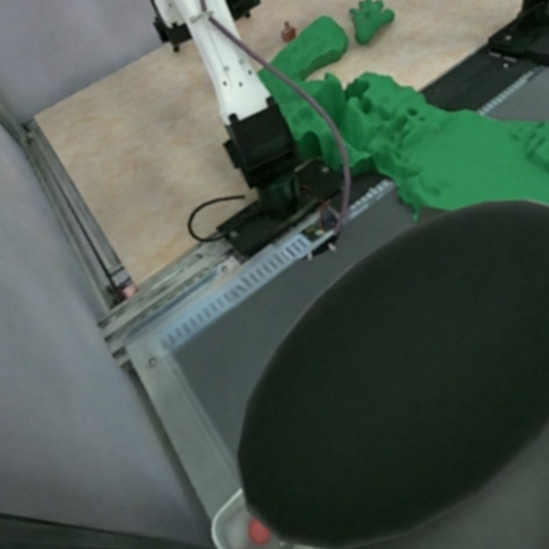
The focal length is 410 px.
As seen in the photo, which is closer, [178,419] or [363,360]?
[363,360]

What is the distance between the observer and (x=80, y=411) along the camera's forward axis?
34.9 centimetres

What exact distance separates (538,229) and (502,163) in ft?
1.804

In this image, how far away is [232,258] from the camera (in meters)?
0.587

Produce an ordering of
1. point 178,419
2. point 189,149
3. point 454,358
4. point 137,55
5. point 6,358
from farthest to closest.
point 137,55 > point 189,149 > point 178,419 > point 6,358 > point 454,358

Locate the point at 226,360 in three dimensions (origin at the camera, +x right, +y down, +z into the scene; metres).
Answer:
(-0.058, 0.102, 0.503)

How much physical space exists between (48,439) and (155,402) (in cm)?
21.8

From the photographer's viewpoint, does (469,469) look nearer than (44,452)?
Yes

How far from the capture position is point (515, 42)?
0.691 metres

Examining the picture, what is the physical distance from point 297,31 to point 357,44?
0.592ft

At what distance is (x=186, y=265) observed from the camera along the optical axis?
0.603m

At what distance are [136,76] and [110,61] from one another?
119mm

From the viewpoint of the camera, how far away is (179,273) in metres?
0.605

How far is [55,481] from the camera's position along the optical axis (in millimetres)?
258

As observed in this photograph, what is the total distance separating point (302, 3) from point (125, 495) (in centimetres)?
115.4

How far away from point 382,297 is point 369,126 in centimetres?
59.8

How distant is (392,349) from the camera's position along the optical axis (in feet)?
0.251

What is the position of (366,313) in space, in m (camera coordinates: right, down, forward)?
(0.018, 0.007, 0.082)

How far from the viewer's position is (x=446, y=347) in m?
0.075

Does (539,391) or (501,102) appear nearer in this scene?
(539,391)

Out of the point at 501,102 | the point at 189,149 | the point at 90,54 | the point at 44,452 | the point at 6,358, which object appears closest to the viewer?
the point at 44,452

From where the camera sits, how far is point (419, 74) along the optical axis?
2.436 ft

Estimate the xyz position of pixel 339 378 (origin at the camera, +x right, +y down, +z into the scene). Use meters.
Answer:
(0.012, 0.019, 0.077)
